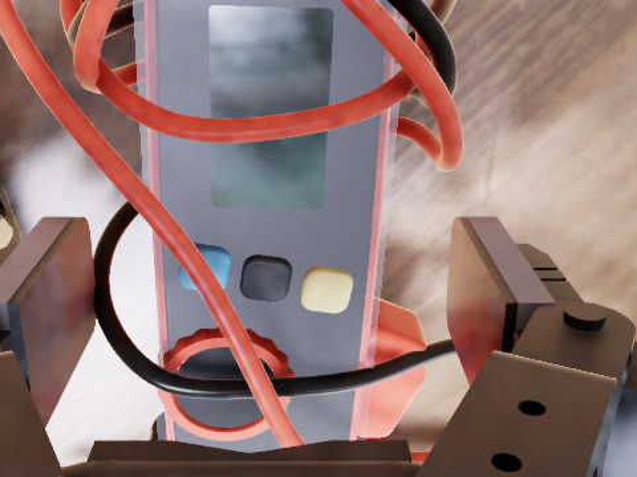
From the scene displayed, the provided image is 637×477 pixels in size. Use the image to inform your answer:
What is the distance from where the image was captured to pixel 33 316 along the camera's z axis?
0.373 ft

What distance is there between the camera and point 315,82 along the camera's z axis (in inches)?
4.93

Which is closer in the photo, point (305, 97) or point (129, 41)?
point (305, 97)

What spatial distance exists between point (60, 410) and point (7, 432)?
14.0 centimetres

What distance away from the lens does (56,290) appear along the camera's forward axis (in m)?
0.12

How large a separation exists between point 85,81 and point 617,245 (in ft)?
0.42

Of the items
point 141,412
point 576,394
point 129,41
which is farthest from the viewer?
point 141,412

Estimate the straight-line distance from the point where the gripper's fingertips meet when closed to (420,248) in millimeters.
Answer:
54

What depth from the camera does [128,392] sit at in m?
0.20

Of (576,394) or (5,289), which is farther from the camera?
(5,289)

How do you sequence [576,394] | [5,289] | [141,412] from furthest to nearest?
[141,412]
[5,289]
[576,394]

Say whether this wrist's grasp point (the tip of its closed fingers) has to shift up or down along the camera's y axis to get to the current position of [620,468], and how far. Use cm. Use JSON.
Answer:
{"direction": "down", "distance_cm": 2.2}

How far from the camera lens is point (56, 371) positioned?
0.12 m

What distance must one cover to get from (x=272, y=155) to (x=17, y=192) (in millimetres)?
78

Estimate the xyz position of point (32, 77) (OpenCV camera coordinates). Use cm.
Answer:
(-4.2, -2.4, 12.0)

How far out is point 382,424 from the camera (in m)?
0.17

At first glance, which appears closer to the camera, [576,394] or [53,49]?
[576,394]

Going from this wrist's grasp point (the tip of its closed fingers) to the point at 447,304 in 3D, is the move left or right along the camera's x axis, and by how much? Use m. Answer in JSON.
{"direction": "right", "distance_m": 0.032}

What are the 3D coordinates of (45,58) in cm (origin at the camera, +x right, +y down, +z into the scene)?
(-5.7, -3.7, 17.1)

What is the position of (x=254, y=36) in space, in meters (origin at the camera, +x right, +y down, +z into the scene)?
(-0.009, -0.030, 0.121)

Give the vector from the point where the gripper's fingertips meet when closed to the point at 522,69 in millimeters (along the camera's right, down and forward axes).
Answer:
(51, -41, 29)

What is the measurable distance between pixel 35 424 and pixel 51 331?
0.05 metres

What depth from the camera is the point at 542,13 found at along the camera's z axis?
0.17 meters

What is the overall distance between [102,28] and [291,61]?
0.03m

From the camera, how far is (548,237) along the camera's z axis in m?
0.19

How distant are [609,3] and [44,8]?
11.5 cm

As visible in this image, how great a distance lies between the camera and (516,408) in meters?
0.07
